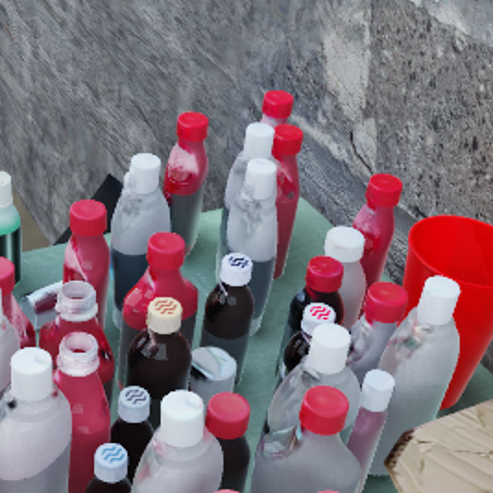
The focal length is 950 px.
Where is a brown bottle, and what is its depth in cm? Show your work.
Position in the image: (222, 309)
Edges: (203, 315), (250, 323)
Apparent size = √((250 - 203)² + (323 - 315)²) = 48 px
Real size ≈ 4.1 cm
Distance = focal length · real size / apparent size = 950 · 4.1 / 48 = 81.1 cm
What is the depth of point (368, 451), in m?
0.732
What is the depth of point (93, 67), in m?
1.755
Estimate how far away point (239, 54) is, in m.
1.282
